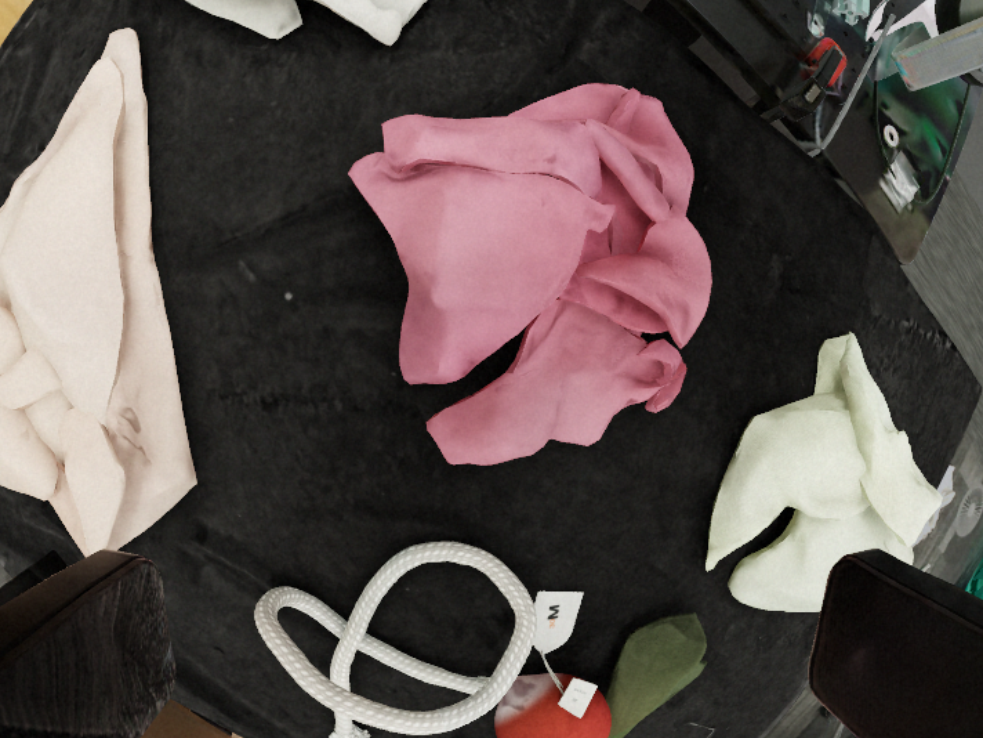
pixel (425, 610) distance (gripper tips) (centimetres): 29.5
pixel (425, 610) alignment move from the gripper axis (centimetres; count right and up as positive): -2.8, -13.9
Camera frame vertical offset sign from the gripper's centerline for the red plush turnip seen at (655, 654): down
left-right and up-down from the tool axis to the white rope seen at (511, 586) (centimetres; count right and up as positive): 2.3, -10.8
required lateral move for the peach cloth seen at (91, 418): left
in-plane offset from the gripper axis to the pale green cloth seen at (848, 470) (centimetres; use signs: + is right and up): 25.5, -5.7
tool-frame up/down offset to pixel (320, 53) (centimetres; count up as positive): 21.1
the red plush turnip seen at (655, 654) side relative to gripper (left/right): right
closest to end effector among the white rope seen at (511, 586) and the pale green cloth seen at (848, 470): white rope
